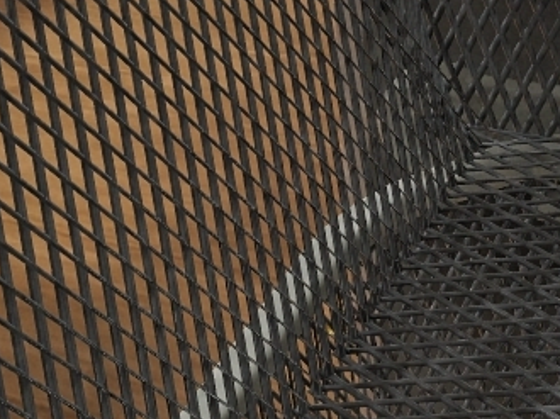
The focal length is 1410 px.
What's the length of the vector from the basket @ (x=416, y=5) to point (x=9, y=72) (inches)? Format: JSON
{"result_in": 29.7}

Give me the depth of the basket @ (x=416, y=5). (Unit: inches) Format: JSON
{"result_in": 11.5}

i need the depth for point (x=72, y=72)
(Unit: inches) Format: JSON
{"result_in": 7.9}

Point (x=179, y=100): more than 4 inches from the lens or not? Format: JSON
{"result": true}

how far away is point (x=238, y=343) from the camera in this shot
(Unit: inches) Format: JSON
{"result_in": 8.8}

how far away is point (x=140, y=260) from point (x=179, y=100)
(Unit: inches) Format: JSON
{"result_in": 23.1}

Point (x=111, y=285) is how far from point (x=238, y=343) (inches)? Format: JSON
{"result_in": 1.2}

